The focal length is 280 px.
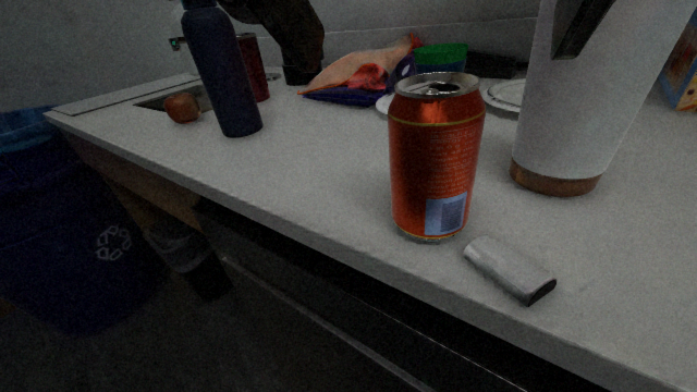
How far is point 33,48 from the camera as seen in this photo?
47.72 inches

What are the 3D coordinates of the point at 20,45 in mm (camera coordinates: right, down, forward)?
(-1390, -639, 1181)

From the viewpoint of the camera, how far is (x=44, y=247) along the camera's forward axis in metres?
0.95

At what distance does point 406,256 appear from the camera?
0.22 metres

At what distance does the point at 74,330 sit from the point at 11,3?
1.36 meters

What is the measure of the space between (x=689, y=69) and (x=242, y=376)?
1311 millimetres

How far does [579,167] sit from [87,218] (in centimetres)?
141.3

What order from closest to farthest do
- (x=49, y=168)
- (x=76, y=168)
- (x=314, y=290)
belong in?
(x=314, y=290), (x=49, y=168), (x=76, y=168)

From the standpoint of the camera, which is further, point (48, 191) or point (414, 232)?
point (48, 191)

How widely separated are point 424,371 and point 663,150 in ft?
1.14

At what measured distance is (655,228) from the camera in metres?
0.22

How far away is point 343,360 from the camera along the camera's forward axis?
0.39 m

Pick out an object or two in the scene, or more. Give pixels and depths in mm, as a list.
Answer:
- white flattened cylinder [501,260]: 191 mm
- crumpled multicolored cloth [376,74]: 550 mm
- blue-green cup [424,53]: 413 mm
- dark blue bottle [232,103]: 450 mm
- orange-red soda can [433,170]: 186 mm

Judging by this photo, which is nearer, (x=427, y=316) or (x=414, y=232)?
(x=414, y=232)

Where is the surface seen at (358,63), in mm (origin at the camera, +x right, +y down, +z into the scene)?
(22, -286, 604)

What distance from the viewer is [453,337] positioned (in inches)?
9.00

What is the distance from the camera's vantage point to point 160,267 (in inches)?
55.34

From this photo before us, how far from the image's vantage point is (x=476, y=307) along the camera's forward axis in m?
0.19
